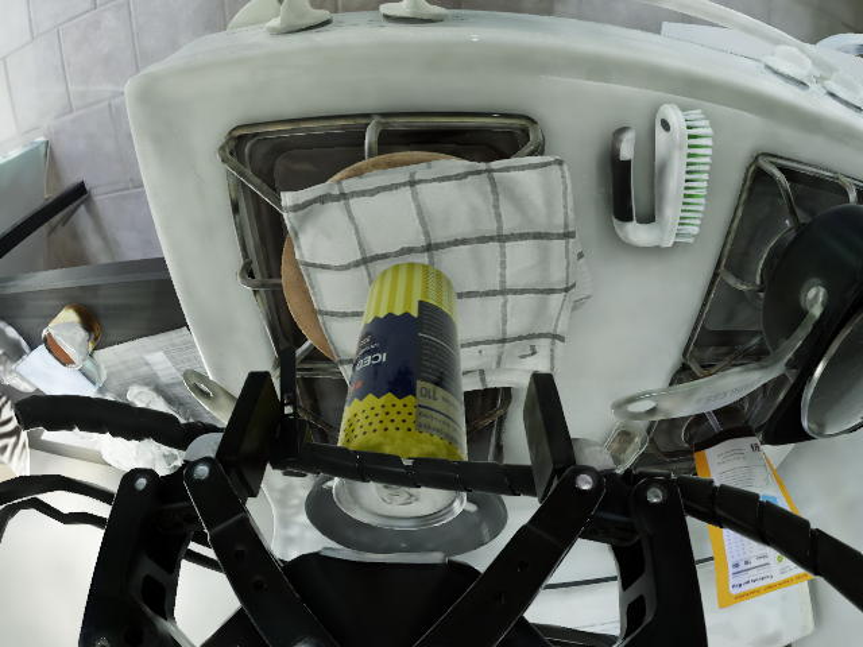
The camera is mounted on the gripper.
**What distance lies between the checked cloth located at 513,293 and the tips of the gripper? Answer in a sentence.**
The separation between the fingertips and the checked cloth located at 513,293 measures 13.7 cm.

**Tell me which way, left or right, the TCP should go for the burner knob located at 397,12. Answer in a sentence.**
Measured against the claw, the burner knob located at 397,12 lies left.

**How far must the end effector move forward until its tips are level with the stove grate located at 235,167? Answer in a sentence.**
Projected onto the approach axis, the distance from the fingertips to the stove grate located at 235,167 comes to 14.0 cm.

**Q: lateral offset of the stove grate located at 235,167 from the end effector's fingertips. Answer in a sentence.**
The horizontal offset in the image from the tool tip to the stove grate located at 235,167 is 11.1 cm to the left.

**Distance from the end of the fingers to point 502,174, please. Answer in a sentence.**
Measured at the fingertips, my distance to point 502,174 is 12.8 cm.

